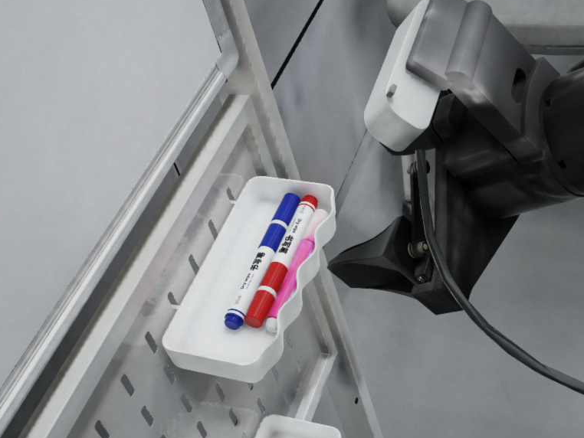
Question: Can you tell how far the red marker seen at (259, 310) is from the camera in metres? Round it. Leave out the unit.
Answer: 0.72

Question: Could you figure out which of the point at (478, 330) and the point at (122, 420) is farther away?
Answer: point at (478, 330)

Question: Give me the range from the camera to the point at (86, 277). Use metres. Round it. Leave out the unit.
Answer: 0.60

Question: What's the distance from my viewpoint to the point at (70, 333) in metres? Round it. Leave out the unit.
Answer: 1.02

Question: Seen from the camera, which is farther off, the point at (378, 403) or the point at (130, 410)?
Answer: point at (378, 403)

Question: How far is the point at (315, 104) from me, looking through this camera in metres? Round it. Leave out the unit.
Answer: 1.60

